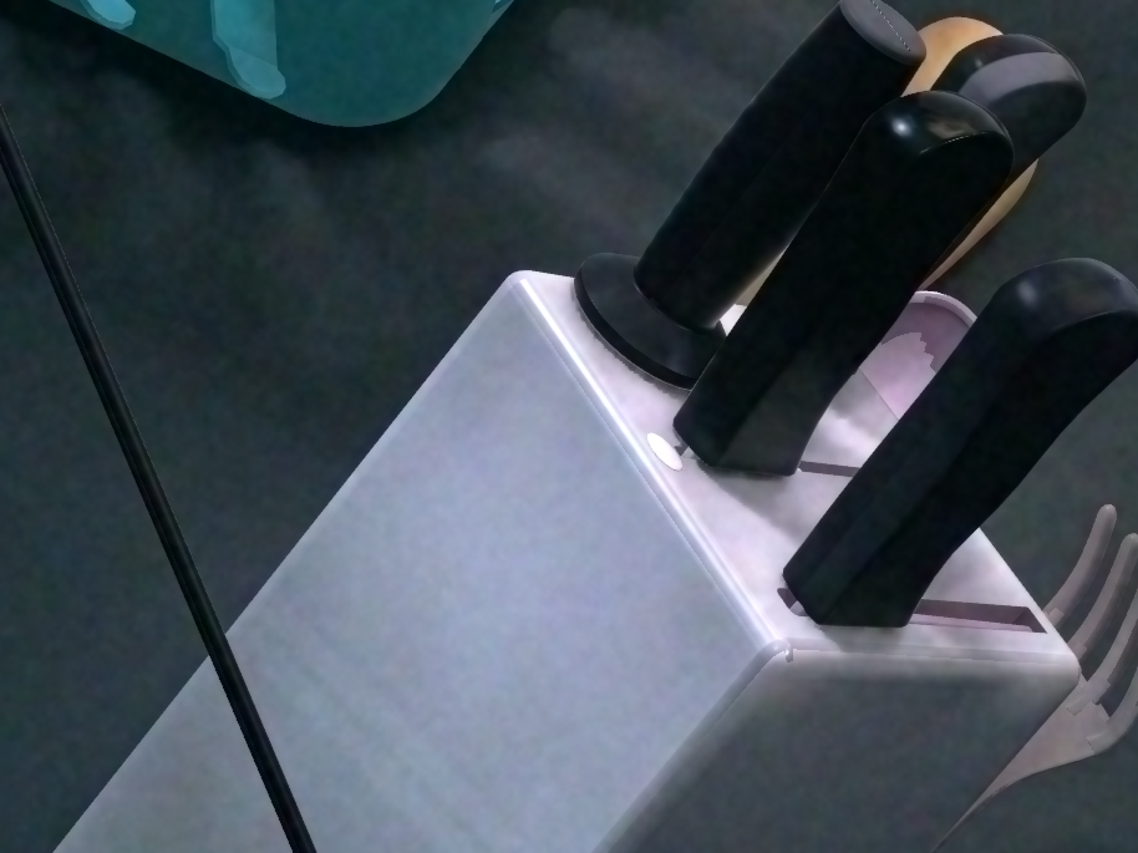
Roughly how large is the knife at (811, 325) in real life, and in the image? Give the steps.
Physical size ≈ 5.7 cm
Opposite edges: (711, 468), (973, 99)
Apparent size = √((973 - 711)² + (468 - 99)²) = 453 px
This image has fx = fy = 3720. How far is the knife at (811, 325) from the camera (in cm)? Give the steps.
Depth = focal length × physical size / apparent size = 3720 × 5.7 / 453 = 46.8 cm
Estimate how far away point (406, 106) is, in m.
0.670
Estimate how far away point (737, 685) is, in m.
0.447
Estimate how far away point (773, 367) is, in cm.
46.1
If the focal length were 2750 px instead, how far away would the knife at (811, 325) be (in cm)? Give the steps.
Depth = focal length × physical size / apparent size = 2750 × 5.7 / 453 = 34.6 cm
